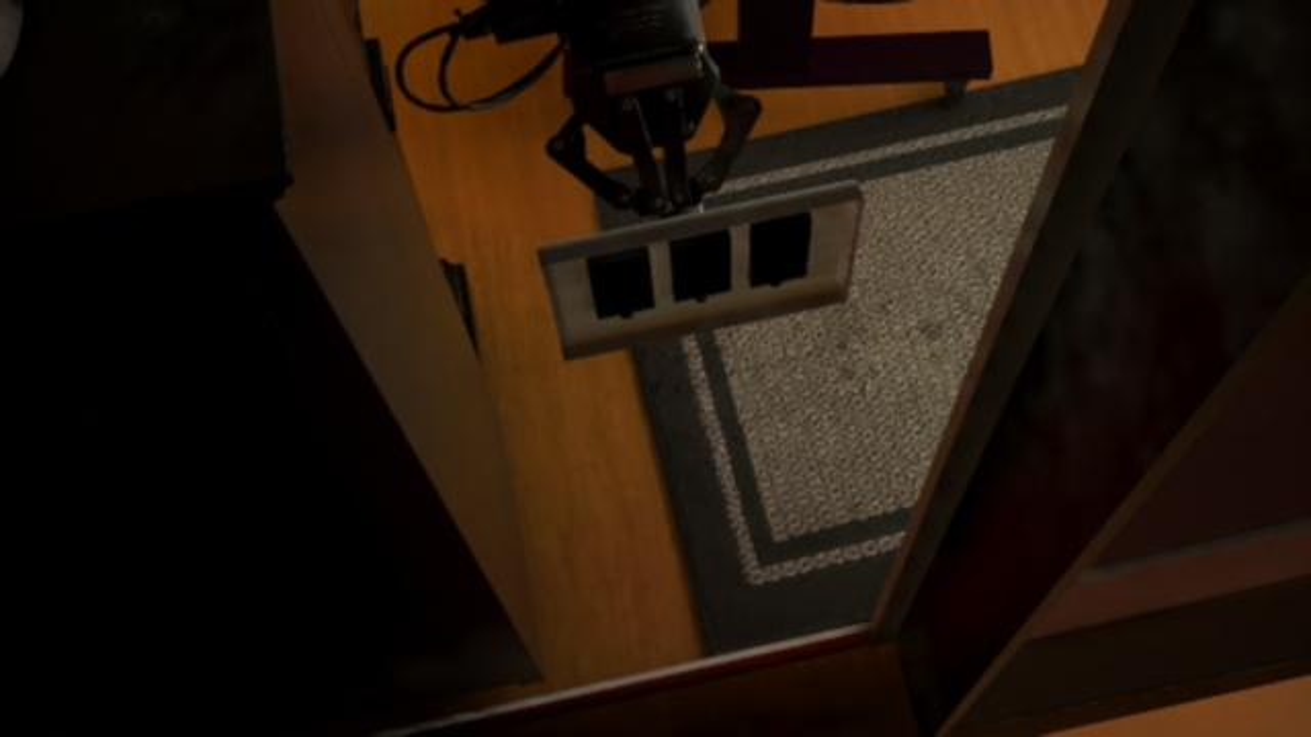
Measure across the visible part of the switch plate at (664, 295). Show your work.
Physical size ≈ 17.9 cm
Edges: (549, 304), (858, 239)
Apparent size = √((858 - 549)² + (304 - 239)²) = 316 px
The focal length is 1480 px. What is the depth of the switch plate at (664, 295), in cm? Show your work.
Distance = focal length × physical size / apparent size = 1480 × 17.9 / 316 = 83.8 cm
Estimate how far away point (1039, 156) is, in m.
2.173
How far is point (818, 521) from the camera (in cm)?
197.1
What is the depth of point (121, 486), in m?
1.044
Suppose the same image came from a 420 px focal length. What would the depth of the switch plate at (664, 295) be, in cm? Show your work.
Distance = focal length × physical size / apparent size = 420 × 17.9 / 316 = 23.8 cm
